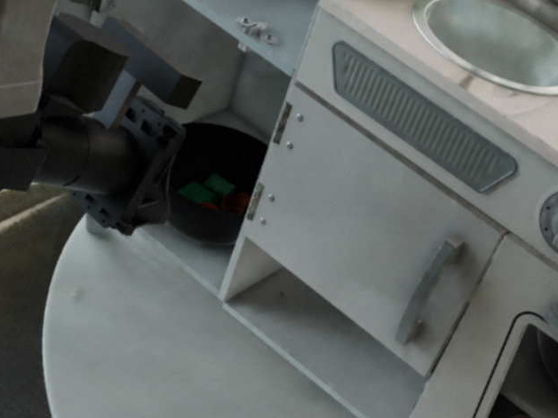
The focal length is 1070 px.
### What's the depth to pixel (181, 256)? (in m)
About 1.178 meters from the camera.

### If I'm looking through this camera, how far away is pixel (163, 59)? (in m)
The depth is 0.811 meters.

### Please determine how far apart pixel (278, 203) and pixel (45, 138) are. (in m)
Around 0.315 meters, point to point.

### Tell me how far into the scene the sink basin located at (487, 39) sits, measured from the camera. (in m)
It's roughly 1.024 meters from the lens.

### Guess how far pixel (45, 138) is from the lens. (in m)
0.774 meters from the camera.

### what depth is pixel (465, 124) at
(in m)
That's 0.880 meters.

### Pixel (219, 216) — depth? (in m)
The depth is 1.146 meters.

